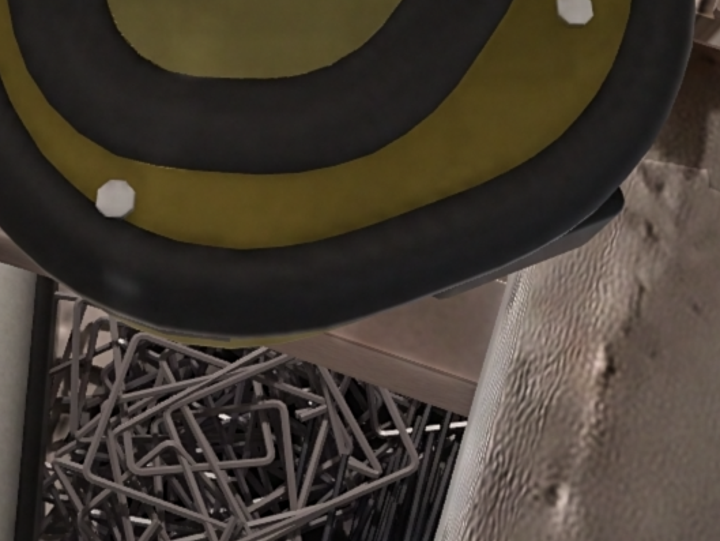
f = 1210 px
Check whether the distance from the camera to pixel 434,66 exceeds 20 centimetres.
No

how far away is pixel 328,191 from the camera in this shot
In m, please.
It's 0.104 metres away.

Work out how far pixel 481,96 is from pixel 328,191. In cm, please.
About 1.6 centimetres.

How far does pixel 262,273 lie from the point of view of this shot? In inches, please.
Pixel 262,273 sits about 4.0 inches away.

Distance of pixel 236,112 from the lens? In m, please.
Roughly 0.104 metres from the viewpoint.

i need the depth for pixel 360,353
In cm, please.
Somewhere near 32.1 centimetres.

